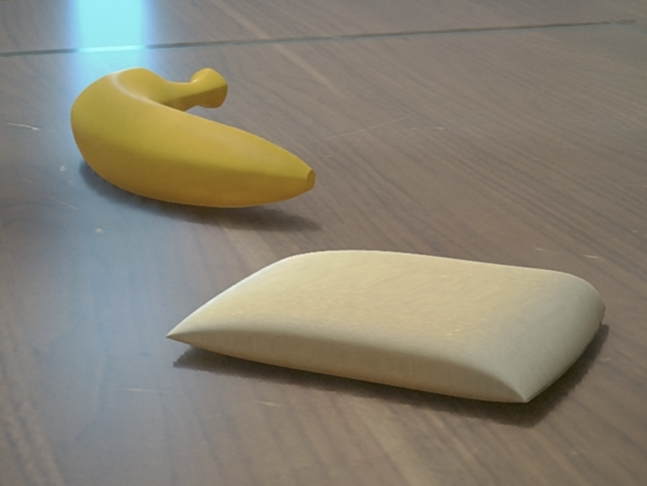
**Tell me the depth offset from point [601, 133] to point [351, 72]. Give it in centimeters.**
Approximately 13.7 cm.

**The yellow toy banana @ [165, 165] is how far from the camera? Give it in centimeters.**
Approximately 55.5 cm.

**depth from camera for point [104, 137]
Give it in centimeters.**
Approximately 57.8 cm.

